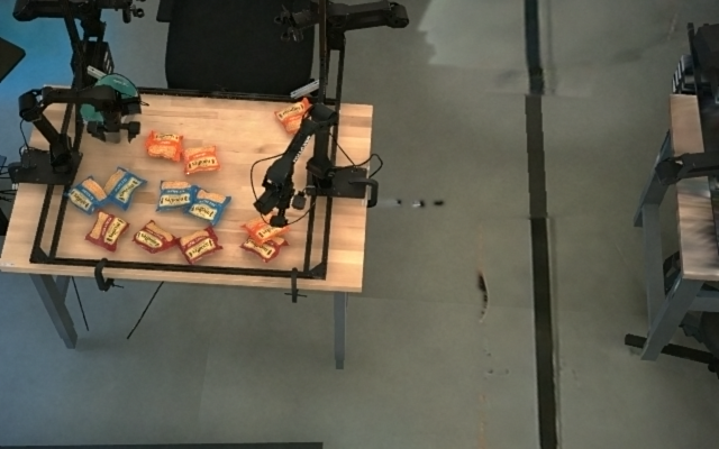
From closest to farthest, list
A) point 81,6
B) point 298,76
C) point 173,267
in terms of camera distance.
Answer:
point 173,267 → point 81,6 → point 298,76

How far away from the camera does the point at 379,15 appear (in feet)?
13.87

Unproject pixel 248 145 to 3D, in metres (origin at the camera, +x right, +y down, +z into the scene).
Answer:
(-0.397, -0.284, 4.142)

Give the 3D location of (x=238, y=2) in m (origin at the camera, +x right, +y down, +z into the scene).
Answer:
(-0.494, -0.908, 4.726)

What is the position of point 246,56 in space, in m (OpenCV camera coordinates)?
(-0.448, -0.666, 4.583)

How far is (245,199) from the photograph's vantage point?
402.7 centimetres

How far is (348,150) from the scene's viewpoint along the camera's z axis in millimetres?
4136

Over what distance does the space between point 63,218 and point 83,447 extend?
101.3cm

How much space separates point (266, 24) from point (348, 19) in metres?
0.57

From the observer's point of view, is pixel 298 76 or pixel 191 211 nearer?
pixel 191 211

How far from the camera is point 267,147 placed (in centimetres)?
413.9

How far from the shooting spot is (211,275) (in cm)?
387.1

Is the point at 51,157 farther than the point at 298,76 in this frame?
No

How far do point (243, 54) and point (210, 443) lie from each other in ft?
5.04

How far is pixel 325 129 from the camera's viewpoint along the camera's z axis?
3.71 meters

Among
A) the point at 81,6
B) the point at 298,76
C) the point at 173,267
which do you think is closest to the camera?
the point at 173,267

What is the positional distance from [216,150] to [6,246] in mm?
793

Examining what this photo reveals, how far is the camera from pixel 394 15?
4221 mm

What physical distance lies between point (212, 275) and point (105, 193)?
1.607 ft

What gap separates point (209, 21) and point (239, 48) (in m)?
0.19

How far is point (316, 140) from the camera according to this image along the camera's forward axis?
3.82 m

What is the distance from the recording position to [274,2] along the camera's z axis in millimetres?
4738
